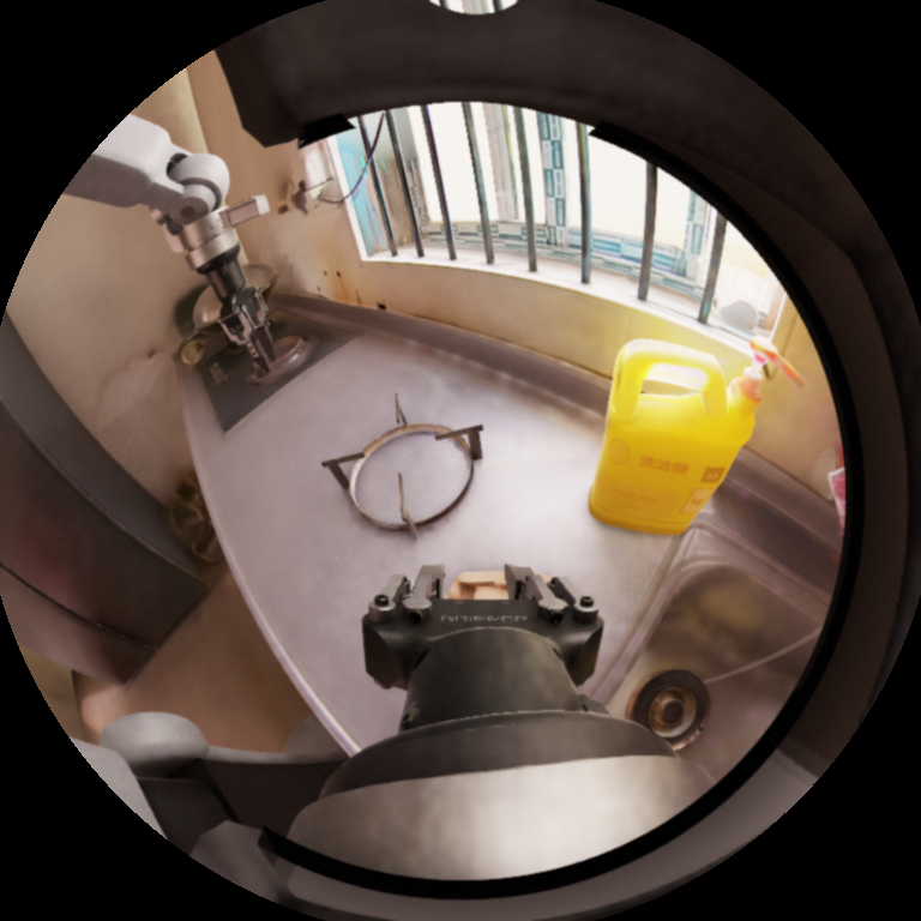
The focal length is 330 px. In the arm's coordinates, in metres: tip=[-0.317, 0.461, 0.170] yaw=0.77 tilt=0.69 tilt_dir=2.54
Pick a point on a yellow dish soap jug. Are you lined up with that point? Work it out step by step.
Yellow dish soap jug: pixel (669, 451)
Where the gripper would land if it went straight down: (484, 599)
Gap right in the picture ≈ 0.180 m
Gap up in the picture ≈ 0.090 m
Picture right, in the arm's axes = (cos(yaw), sin(yaw)) = (cos(0.77), sin(0.77)) = (0.718, 0.696)
Picture up, in the arm's axes = (-sin(yaw), cos(yaw)) = (-0.696, 0.718)
Move = gap right · picture right + gap up · picture up = 0.180 · (0.718, 0.696) + 0.090 · (-0.696, 0.718) = (0.067, 0.190) m
Target = tip + move = (-0.317, 0.461) + (0.067, 0.190) = (-0.250, 0.651) m
Distance to move = √(0.067² + 0.190²) = 0.201 m
Lined up (within 0.02 m)? 0.201 ≥ 0.02, so no
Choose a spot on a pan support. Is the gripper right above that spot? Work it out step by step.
Pan support: pixel (440, 516)
Where the gripper would land if it went straight down: (484, 599)
Gap right in the picture ≈ -0.058 m
Gap up in the picture ≈ 0.121 m
Picture right, in the arm's axes = (cos(yaw), sin(yaw)) = (cos(0.77), sin(0.77)) = (0.718, 0.696)
Picture up, in the arm's axes = (-sin(yaw), cos(yaw)) = (-0.696, 0.718)
Move = gap right · picture right + gap up · picture up = -0.058 · (0.718, 0.696) + 0.121 · (-0.696, 0.718) = (-0.126, 0.047) m
Target = tip + move = (-0.317, 0.461) + (-0.126, 0.047) = (-0.443, 0.508) m
Distance to move = √((-0.126)² + 0.047²) = 0.134 m
Lined up (within 0.02 m)? 0.134 ≥ 0.02, so no
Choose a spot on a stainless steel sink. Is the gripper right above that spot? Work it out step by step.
Stainless steel sink: pixel (717, 601)
Where the gripper would land if it went straight down: (484, 599)
Gap right in the picture ≈ 0.345 m
Gap up in the picture ≈ -0.010 m
Picture right, in the arm's axes = (cos(yaw), sin(yaw)) = (cos(0.77), sin(0.77)) = (0.718, 0.696)
Picture up, in the arm's axes = (-sin(yaw), cos(yaw)) = (-0.696, 0.718)
Move = gap right · picture right + gap up · picture up = 0.345 · (0.718, 0.696) + (-0.010) · (-0.696, 0.718) = (0.255, 0.233) m
Target = tip + move = (-0.317, 0.461) + (0.255, 0.233) = (-0.062, 0.694) m
Distance to move = √(0.255² + 0.233²) = 0.345 m
Lined up (within 0.02 m)? 0.345 ≥ 0.02, so no
